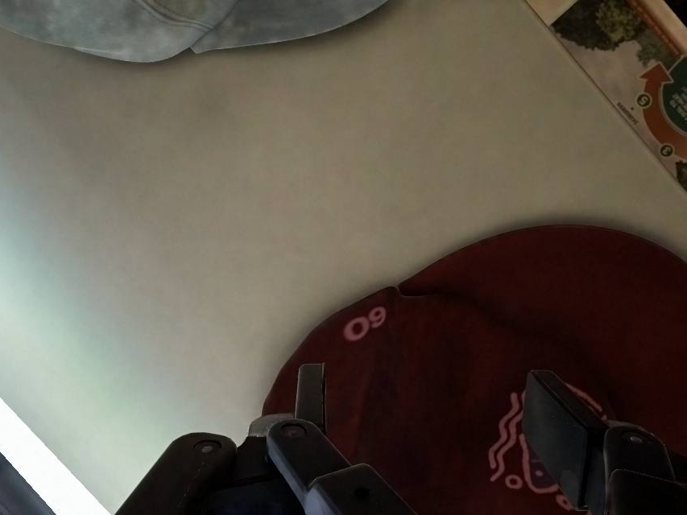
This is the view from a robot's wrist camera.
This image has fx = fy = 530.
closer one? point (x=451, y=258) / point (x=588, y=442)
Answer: Going with point (x=588, y=442).
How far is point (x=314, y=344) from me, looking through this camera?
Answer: Its depth is about 29.3 cm.
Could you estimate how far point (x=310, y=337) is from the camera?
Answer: The depth is 30.0 cm.
